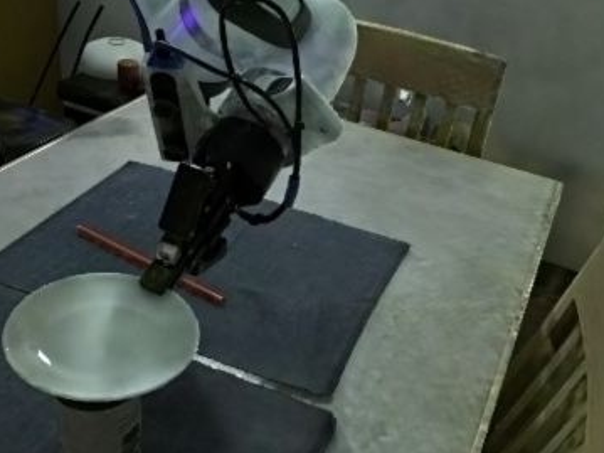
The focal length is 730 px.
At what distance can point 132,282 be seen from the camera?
610 mm

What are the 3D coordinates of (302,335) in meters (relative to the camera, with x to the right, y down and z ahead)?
(0.001, 0.122, 0.813)

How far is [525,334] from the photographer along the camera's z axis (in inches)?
81.57

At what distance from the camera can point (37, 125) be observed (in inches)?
48.59

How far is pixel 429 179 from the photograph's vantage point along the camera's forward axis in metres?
1.175

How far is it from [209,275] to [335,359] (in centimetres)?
20.0

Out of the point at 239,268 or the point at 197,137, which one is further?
the point at 239,268

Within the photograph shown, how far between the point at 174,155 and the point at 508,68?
4.891 feet

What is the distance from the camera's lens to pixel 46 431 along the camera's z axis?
667mm

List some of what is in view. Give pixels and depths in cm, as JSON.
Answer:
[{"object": "white plate", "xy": [108, 354], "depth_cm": 54.8}]

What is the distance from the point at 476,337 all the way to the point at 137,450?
16.28 inches

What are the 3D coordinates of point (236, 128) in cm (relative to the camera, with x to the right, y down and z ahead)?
(-5.7, -8.6, 65.6)

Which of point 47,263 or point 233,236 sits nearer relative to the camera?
point 47,263

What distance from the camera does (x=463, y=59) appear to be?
132.5 cm

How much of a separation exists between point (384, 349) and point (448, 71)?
70.1 cm

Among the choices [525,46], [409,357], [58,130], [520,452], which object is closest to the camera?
[409,357]

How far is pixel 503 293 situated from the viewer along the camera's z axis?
92.4 centimetres

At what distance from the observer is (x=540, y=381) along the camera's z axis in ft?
2.904
